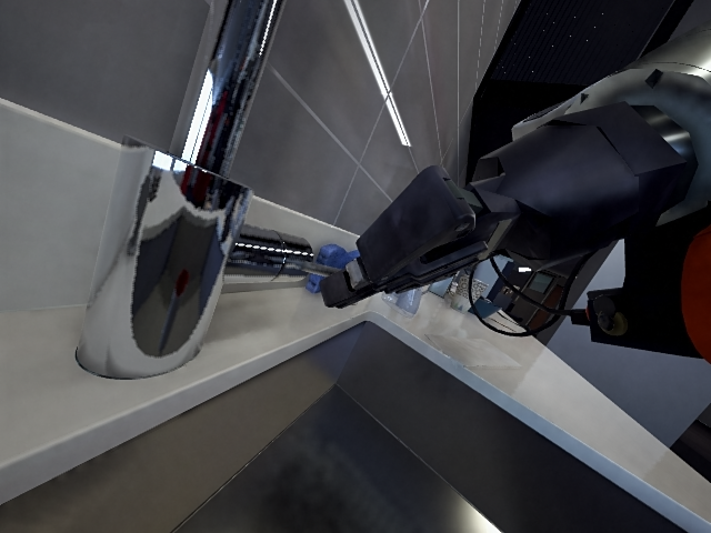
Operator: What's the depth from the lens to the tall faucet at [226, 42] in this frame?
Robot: I'd estimate 8.8 centimetres.
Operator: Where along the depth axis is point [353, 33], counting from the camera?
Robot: The depth is 21.2 centimetres.
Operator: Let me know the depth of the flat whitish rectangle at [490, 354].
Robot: 39.7 centimetres from the camera.
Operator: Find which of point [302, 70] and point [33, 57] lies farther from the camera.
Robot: Point [302, 70] is the more distant one.
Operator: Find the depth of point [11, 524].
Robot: It's roughly 7.7 centimetres from the lens.
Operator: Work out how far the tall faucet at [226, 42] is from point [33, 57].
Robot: Close to 8.9 centimetres.
